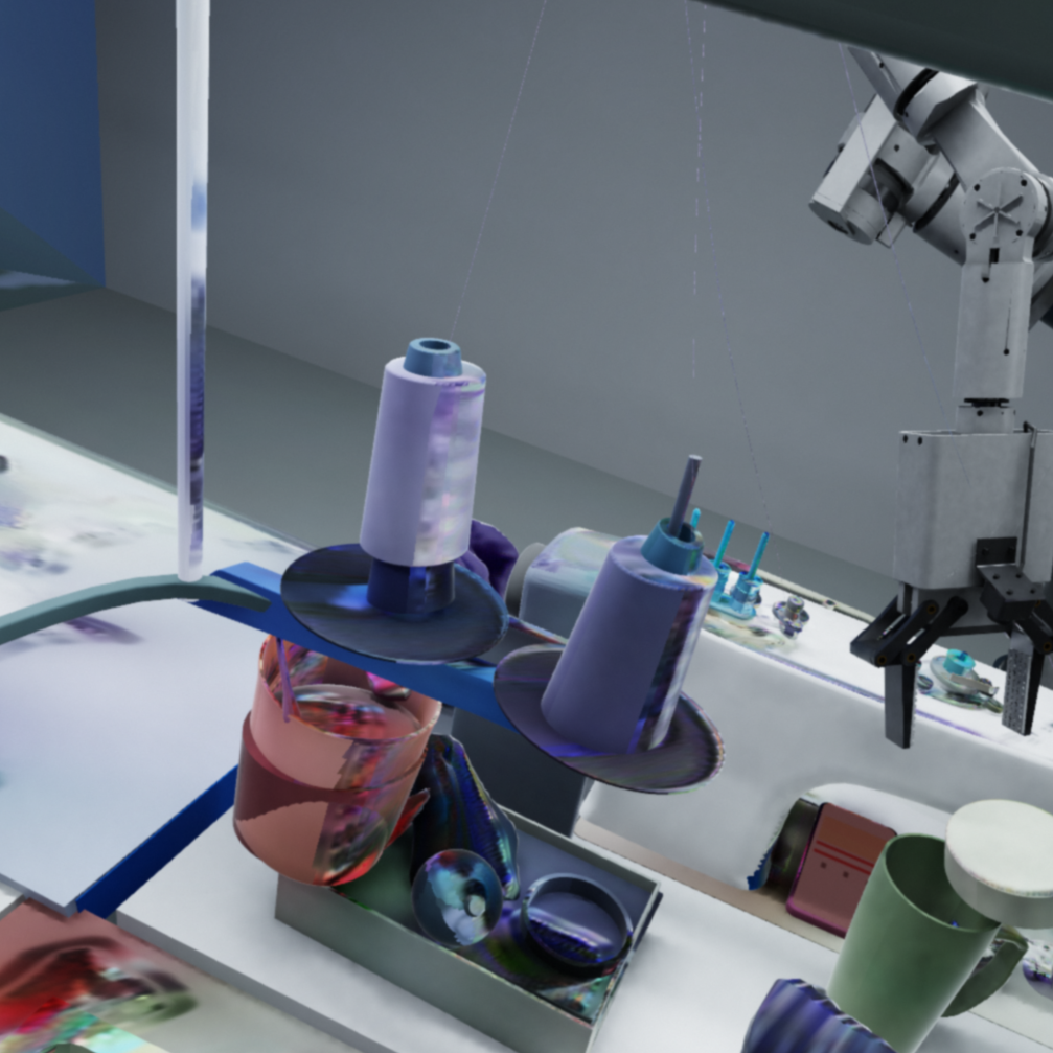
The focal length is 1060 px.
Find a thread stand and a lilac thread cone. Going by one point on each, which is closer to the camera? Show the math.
Thread stand: at (477, 623), depth ≈ 63.4 cm
Lilac thread cone: at (433, 411), depth ≈ 55.1 cm
Comparison: 55.1 < 63.4
Closer to the camera: lilac thread cone
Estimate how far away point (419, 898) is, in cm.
74.0
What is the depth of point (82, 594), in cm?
62.6
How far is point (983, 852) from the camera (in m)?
0.72
